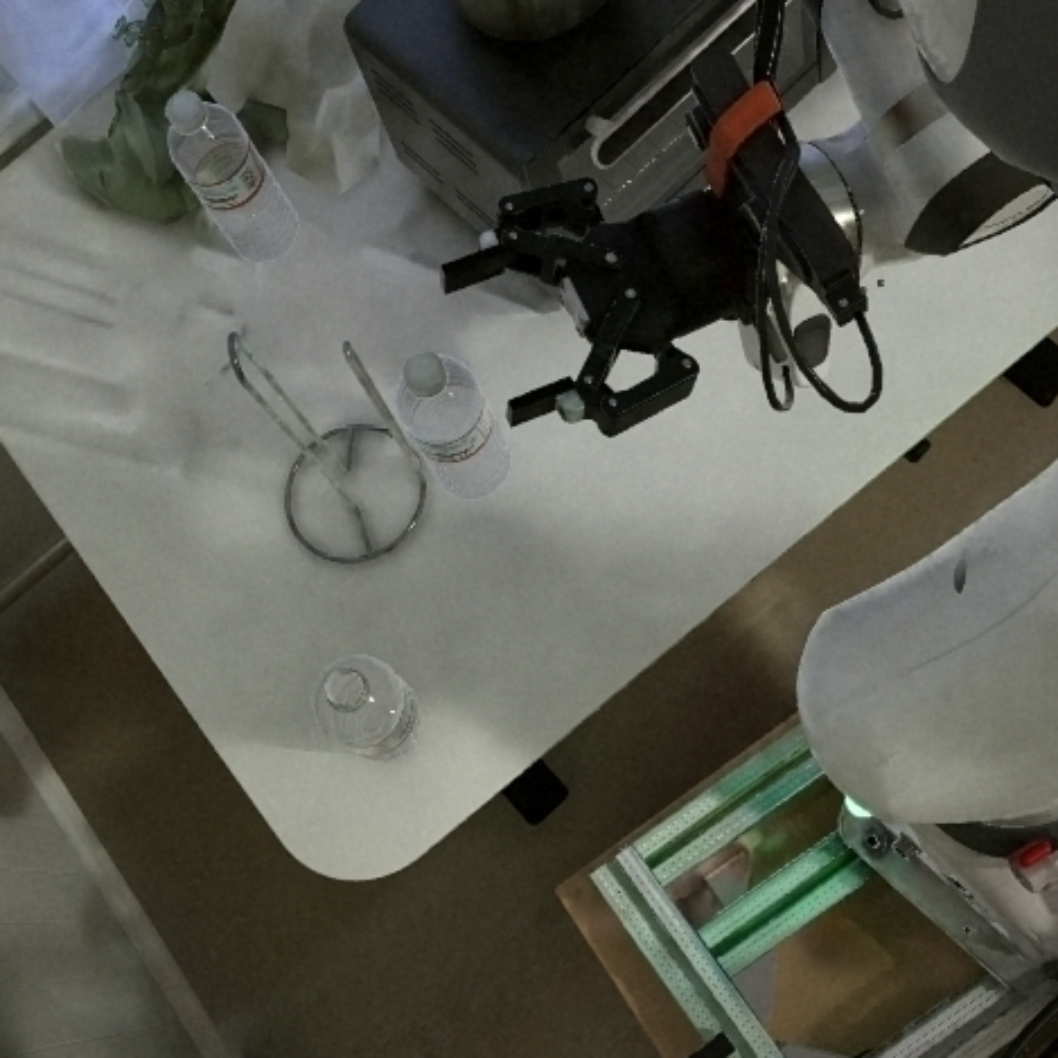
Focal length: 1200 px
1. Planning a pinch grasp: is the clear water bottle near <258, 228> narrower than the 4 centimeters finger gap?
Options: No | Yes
No
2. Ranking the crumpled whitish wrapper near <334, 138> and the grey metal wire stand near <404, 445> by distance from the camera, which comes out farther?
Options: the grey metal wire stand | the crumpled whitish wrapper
the crumpled whitish wrapper
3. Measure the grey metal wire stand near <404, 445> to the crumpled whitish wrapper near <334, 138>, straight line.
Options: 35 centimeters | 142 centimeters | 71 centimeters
35 centimeters
